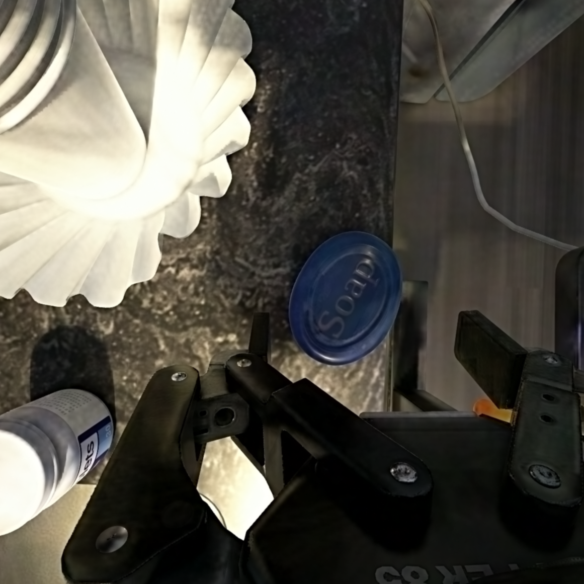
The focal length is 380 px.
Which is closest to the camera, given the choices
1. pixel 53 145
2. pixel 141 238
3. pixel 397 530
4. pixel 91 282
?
pixel 397 530

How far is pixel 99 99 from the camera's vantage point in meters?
0.15

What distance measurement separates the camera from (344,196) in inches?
8.95

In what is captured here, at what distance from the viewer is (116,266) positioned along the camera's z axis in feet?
0.61

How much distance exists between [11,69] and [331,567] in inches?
5.58

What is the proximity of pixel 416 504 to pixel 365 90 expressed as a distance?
8.97 inches

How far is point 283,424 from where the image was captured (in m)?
0.09

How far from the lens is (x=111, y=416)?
8.58 inches

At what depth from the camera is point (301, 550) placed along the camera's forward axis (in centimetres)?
6.4

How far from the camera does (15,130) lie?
11.9 cm

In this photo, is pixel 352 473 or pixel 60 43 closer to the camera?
pixel 352 473

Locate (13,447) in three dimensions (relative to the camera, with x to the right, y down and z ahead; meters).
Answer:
(-0.115, 0.064, 0.154)

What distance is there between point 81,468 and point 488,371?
0.19m

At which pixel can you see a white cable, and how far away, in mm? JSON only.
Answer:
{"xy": [438, 42], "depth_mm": 533}

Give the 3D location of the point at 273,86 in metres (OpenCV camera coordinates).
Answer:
(-0.011, -0.124, 0.227)

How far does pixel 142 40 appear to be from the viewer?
0.702 feet

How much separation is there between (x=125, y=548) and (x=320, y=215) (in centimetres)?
19.1

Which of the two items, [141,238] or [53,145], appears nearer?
[53,145]
